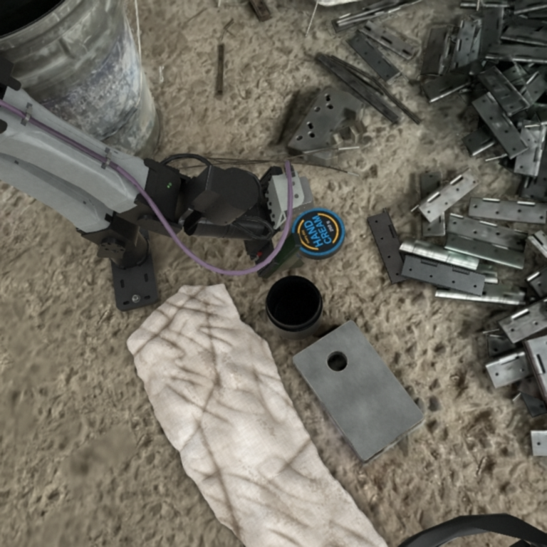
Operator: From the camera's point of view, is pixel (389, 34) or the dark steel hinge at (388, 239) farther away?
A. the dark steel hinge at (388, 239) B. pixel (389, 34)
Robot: B.
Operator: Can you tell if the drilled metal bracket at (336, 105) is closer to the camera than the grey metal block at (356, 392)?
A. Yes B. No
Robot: B.
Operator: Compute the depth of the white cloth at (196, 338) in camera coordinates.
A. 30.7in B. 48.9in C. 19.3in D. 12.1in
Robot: A.
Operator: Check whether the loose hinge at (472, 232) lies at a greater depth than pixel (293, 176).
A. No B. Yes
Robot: B.
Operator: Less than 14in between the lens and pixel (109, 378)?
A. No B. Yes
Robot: A.
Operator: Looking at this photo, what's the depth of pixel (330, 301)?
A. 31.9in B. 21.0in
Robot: A.
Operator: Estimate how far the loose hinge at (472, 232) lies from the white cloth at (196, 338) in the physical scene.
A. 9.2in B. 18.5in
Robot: B.
